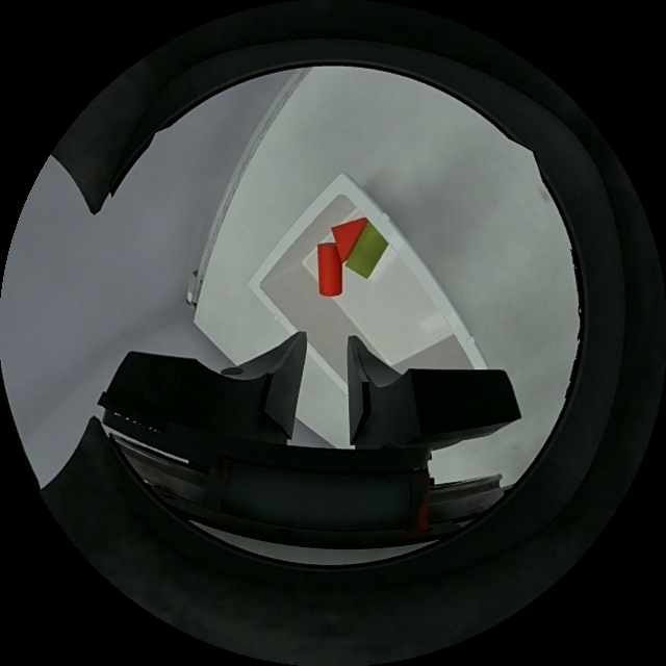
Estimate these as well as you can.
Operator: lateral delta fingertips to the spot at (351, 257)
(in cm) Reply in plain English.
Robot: Just about 1.6cm right.
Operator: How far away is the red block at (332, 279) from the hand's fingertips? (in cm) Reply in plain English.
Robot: 9.0cm away.
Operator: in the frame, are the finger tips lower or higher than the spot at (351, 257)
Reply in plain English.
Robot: In the frame, the finger tips appear lower than the spot at (351, 257).
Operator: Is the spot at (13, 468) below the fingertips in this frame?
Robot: Yes.
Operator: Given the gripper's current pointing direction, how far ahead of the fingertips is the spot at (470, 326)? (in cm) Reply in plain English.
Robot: About 5.2cm, forward only.
